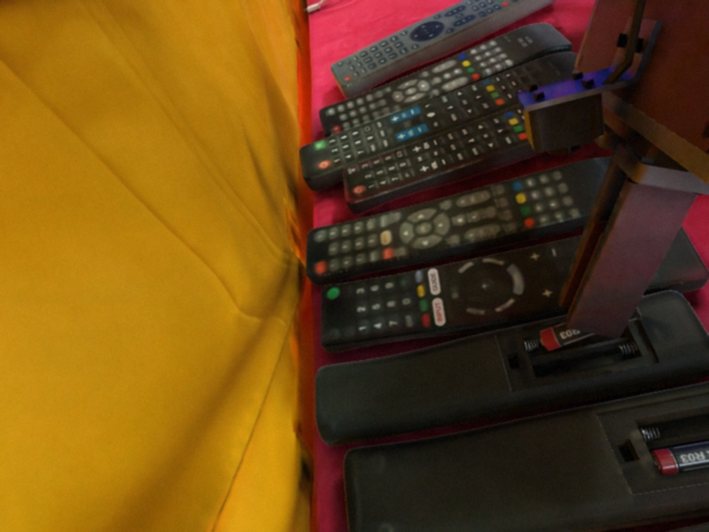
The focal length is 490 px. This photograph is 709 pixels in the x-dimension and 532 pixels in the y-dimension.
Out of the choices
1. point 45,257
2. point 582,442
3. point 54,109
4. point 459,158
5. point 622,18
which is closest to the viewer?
point 45,257

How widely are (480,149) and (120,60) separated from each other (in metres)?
0.22

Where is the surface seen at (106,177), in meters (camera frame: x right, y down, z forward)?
(-0.090, -0.032, 0.179)

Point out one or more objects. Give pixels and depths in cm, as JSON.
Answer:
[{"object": "black remote", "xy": [402, 127], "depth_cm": 37.6}, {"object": "grey remote", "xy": [476, 19], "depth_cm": 43.7}]

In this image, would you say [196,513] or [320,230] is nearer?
[196,513]

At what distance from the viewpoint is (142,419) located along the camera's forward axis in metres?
0.17

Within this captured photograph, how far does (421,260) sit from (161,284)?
6.49 inches

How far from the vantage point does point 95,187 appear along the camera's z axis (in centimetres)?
17.2

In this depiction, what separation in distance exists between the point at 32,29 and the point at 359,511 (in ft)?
0.73

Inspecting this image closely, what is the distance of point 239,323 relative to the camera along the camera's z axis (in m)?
0.25

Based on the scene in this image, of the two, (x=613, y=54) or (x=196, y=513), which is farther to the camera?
(x=613, y=54)

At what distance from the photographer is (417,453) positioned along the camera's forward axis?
22.9 centimetres

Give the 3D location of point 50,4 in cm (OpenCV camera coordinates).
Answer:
(-10.8, -9.3, 17.6)

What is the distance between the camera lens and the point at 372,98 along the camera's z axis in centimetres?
42.2

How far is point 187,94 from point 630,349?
25.7 centimetres

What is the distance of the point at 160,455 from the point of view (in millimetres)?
171

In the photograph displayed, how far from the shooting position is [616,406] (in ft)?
0.70

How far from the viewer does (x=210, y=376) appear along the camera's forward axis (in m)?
0.21
